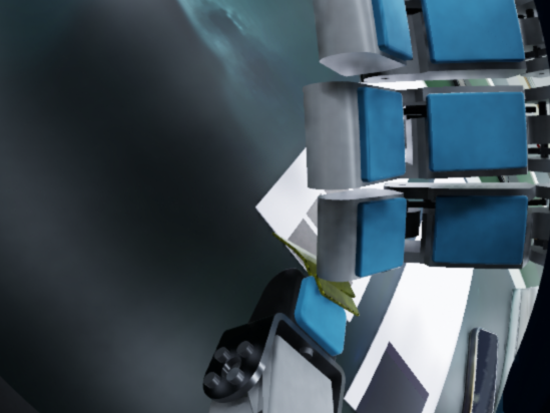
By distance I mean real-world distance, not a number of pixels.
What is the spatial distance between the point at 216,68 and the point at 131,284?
0.411ft

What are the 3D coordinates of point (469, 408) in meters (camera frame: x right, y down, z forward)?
(0.185, 0.198, 0.270)

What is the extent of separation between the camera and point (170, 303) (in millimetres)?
140

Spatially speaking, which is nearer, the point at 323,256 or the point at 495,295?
the point at 323,256

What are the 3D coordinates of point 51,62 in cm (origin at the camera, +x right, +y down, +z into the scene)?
(-9.9, -6.1, 12.6)

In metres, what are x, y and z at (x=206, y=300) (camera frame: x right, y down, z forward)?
(-0.029, 0.042, 0.151)

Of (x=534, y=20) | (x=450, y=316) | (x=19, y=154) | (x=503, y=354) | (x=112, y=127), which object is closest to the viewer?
(x=534, y=20)

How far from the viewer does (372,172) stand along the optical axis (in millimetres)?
79

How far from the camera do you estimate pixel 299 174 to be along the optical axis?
8.10 inches

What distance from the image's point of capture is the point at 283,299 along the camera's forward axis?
0.102 meters

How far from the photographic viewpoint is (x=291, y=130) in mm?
214

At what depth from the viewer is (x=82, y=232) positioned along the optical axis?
123 mm

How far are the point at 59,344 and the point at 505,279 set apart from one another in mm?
522

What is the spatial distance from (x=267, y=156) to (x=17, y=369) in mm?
160

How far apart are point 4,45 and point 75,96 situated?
43 mm

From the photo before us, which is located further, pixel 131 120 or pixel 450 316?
pixel 450 316

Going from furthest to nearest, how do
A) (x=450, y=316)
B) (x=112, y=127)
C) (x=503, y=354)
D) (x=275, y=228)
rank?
1. (x=503, y=354)
2. (x=450, y=316)
3. (x=275, y=228)
4. (x=112, y=127)

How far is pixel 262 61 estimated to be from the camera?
21.4 cm

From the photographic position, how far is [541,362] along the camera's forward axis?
1.7 centimetres

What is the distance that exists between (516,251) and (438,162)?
4.2 centimetres

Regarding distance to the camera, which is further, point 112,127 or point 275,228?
point 275,228

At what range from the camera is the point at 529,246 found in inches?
3.95

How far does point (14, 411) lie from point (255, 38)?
20.73 inches
